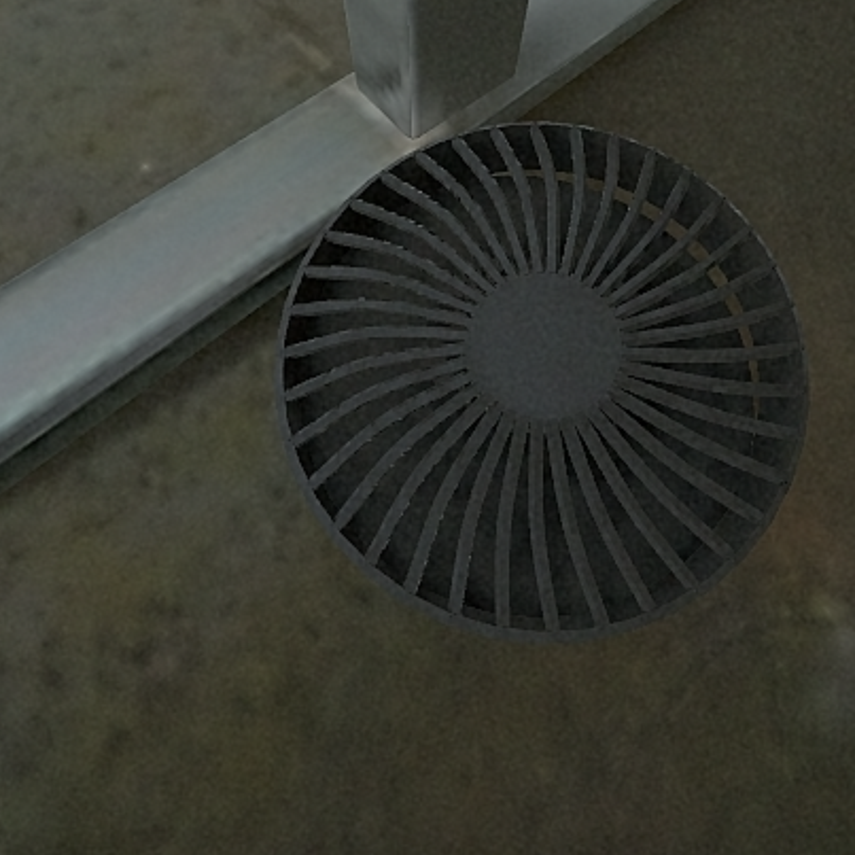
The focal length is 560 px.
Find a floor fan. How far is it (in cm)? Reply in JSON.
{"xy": [478, 323], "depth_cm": 20.8}
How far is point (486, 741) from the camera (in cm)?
23.6
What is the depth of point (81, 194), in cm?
30.0
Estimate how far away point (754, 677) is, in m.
0.26
